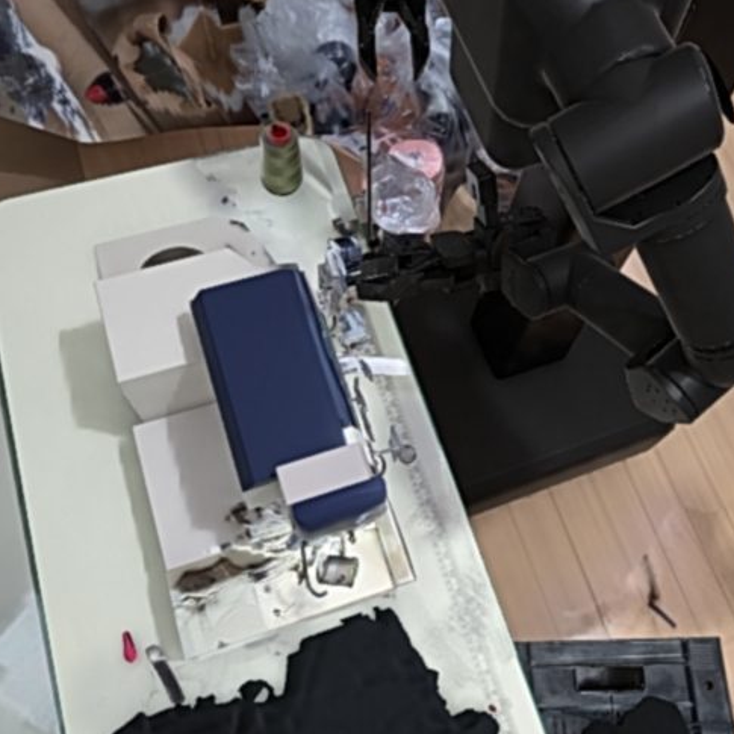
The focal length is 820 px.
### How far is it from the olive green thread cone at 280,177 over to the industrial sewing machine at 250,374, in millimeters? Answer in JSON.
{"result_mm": 506}

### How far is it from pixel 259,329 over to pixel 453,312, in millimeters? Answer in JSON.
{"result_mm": 899}

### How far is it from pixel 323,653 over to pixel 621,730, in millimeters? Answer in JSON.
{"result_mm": 453}

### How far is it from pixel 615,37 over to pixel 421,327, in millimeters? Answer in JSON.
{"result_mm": 1086}

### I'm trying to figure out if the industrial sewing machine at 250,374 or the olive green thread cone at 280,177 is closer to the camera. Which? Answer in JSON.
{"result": "industrial sewing machine"}

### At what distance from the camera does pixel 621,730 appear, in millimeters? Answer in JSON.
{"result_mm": 1128}

